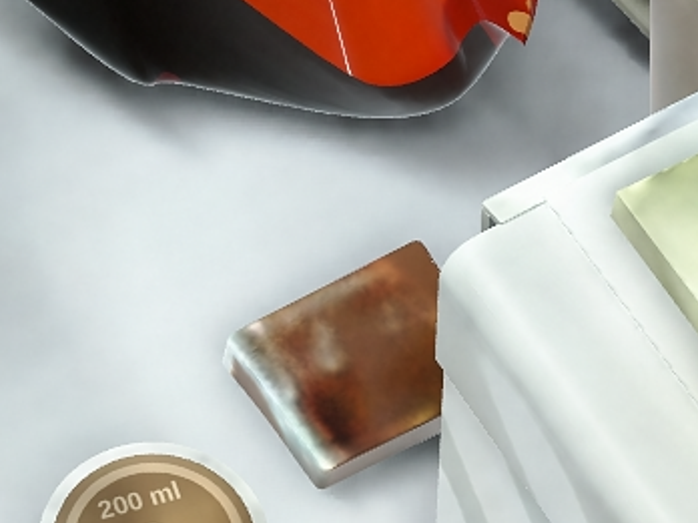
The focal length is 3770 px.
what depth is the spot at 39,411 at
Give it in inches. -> 31.8
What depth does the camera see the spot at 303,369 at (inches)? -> 31.4
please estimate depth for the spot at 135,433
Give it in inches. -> 31.7
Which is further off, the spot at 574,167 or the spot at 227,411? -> spot at 227,411
